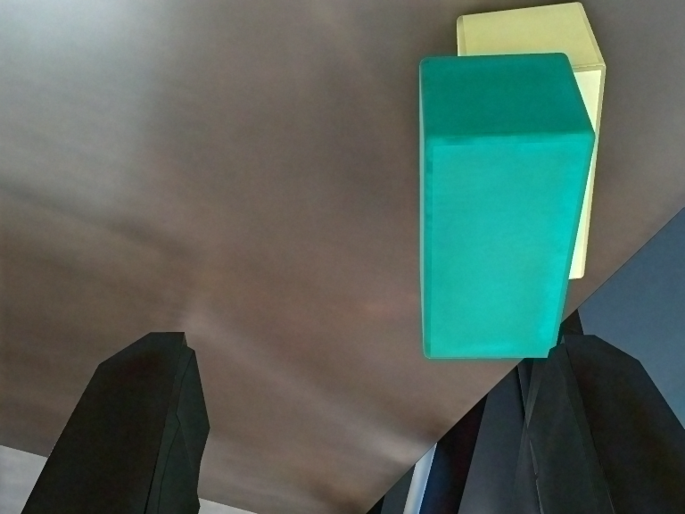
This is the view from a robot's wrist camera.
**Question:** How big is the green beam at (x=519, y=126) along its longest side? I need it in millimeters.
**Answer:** It comes to about 65 millimetres.

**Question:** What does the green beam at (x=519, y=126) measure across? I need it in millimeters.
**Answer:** My estimate is 29 millimetres.

